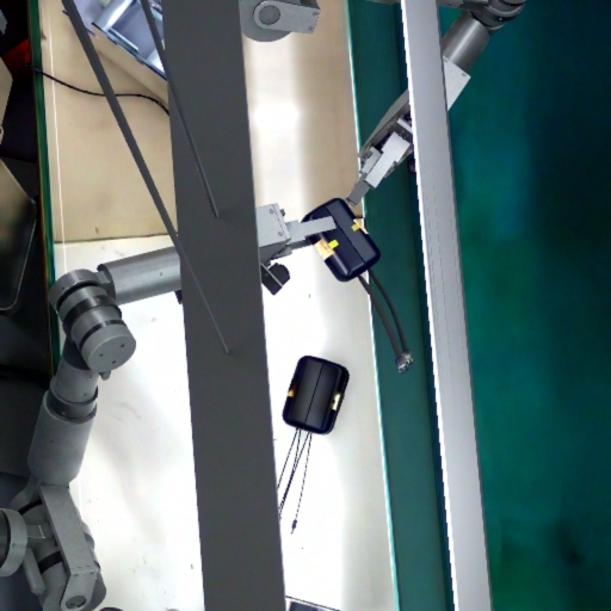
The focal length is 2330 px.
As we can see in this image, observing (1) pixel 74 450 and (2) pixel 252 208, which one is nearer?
(2) pixel 252 208

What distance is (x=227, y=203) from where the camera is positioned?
163.3cm

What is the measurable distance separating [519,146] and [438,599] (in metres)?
0.571

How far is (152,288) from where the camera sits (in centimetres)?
249.3

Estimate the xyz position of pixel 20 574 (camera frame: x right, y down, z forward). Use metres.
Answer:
(-0.443, 0.419, 3.633)

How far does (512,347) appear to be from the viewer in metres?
2.869

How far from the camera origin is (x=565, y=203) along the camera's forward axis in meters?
2.895

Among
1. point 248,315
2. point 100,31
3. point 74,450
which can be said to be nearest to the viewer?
point 248,315

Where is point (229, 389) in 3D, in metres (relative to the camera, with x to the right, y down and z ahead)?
(-0.052, 0.058, 1.610)

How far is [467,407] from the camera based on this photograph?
167.0cm

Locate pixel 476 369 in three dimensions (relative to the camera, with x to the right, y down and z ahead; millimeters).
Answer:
(210, 78, 2866)

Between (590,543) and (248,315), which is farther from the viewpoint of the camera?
(590,543)

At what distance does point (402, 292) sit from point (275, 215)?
0.404 metres

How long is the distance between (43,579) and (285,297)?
508 millimetres

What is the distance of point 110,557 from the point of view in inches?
111.49

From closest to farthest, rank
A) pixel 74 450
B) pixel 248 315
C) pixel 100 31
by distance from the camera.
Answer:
pixel 248 315
pixel 74 450
pixel 100 31

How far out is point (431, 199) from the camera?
5.554ft

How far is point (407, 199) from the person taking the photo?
9.486 feet

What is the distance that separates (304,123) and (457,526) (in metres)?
1.312

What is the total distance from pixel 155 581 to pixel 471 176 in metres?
0.635

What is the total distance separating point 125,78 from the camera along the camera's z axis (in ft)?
9.585

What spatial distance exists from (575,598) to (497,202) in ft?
1.629

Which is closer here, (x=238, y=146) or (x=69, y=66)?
(x=238, y=146)
